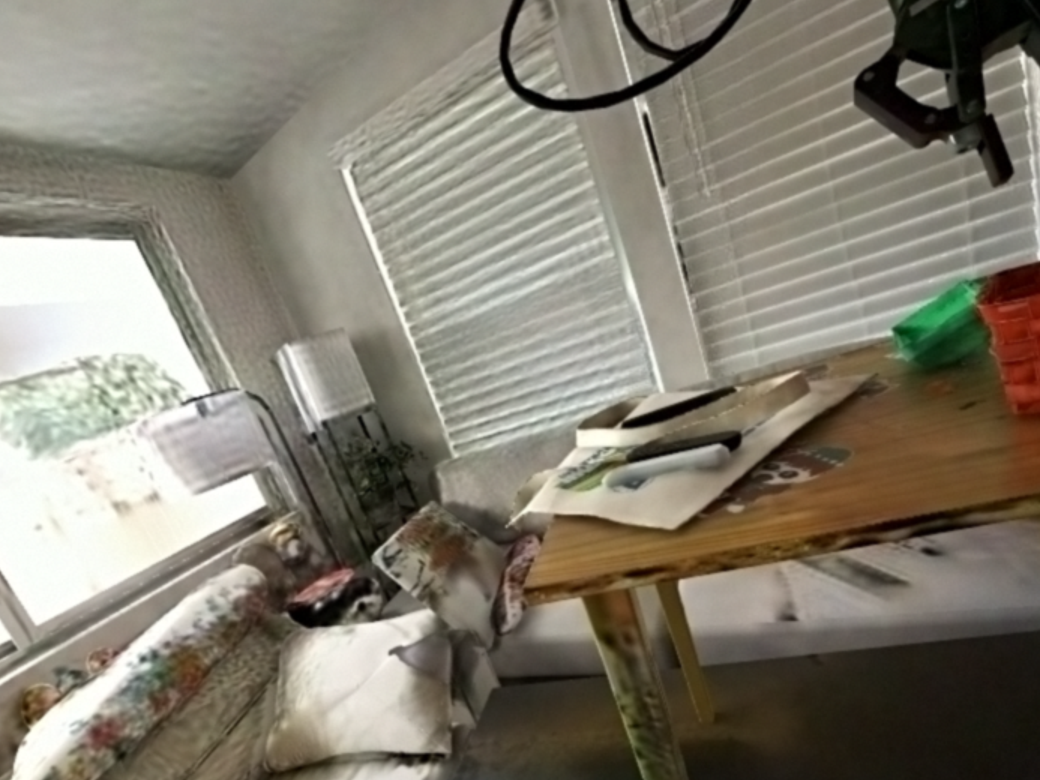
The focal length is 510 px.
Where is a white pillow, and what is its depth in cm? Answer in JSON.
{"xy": [329, 674], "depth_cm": 128.6}
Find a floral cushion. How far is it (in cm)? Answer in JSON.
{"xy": [438, 558], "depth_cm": 141.0}
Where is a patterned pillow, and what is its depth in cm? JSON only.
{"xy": [77, 726], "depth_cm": 105.5}
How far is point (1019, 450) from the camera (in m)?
0.316
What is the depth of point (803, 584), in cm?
110.7
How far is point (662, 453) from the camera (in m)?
0.490
